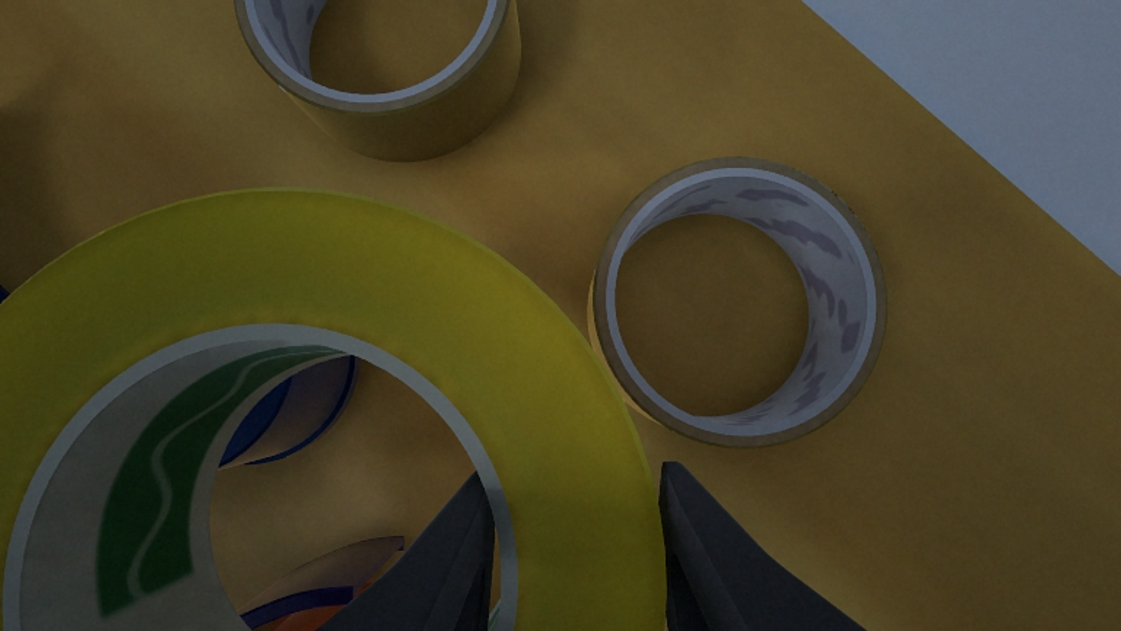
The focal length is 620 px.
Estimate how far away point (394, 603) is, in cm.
6.8
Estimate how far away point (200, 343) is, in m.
0.103
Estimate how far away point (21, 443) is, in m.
0.101
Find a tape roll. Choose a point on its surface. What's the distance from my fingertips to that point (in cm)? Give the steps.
Where the fingertips would meet: at (575, 494), depth ≈ 11.1 cm
Tape roll: at (825, 263), depth ≈ 21.2 cm
Forward = object depth − fingertip depth = 21.2 − 11.1 = 10.1 cm
Right of the fingertips ≈ 8.8 cm
Down from the fingertips ≈ -5.0 cm
Distance = √(forward² + right² + down²) = √(10.1² + 8.8² + (-5.0)²) = 14.3 cm
